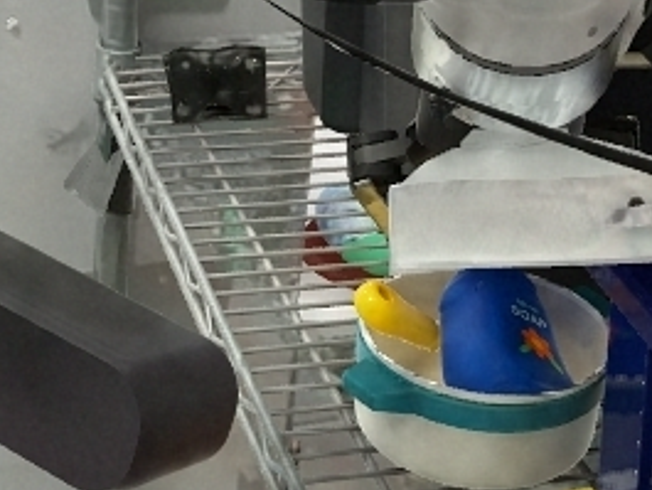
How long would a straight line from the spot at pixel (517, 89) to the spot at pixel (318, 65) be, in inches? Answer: 18.5 in
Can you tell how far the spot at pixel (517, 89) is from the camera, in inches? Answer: 31.6 in
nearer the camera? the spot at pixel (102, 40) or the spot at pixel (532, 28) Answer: the spot at pixel (532, 28)
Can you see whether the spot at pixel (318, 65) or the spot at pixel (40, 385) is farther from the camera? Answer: the spot at pixel (318, 65)
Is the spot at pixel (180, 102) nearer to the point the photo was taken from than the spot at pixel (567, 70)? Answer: no
